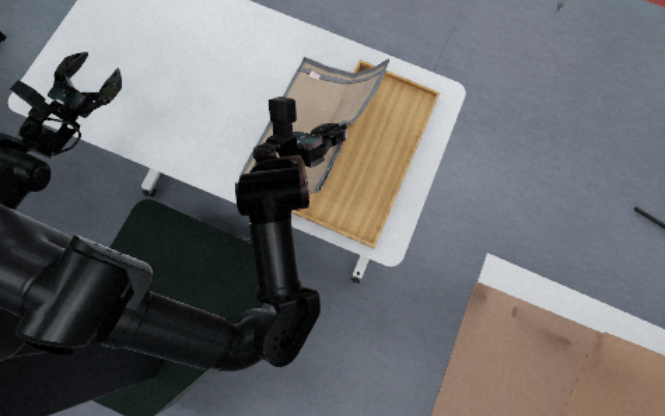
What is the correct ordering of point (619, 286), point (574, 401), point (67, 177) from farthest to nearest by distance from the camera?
point (67, 177) > point (619, 286) > point (574, 401)

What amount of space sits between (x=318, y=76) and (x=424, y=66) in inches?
43.50

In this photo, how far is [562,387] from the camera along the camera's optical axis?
1767 millimetres

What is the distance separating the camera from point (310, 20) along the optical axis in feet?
7.337

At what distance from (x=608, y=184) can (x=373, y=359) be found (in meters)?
1.411

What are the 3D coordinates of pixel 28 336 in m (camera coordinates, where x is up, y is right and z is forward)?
(-0.161, -0.377, 0.566)

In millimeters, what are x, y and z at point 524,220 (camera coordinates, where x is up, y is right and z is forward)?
(-59, 911, 1952)

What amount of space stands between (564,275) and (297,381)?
1.283 metres

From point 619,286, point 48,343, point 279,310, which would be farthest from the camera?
point 619,286

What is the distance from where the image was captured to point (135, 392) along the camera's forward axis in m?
1.513

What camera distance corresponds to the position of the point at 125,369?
49.38 inches

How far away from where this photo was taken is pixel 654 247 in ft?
6.258

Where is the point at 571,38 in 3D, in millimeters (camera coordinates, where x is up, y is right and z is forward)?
(915, 1295, 2190)

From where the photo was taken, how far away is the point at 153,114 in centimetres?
124.6

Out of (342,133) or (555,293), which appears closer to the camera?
(342,133)

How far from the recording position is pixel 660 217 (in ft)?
6.368

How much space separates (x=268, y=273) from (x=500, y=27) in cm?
208.0

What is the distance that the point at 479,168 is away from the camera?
2.019 metres

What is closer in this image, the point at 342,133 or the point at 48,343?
the point at 48,343

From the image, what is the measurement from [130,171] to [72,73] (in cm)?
98.7

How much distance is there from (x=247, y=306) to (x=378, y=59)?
966mm

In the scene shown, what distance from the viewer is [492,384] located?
1.778 metres

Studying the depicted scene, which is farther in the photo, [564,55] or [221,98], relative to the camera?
[564,55]
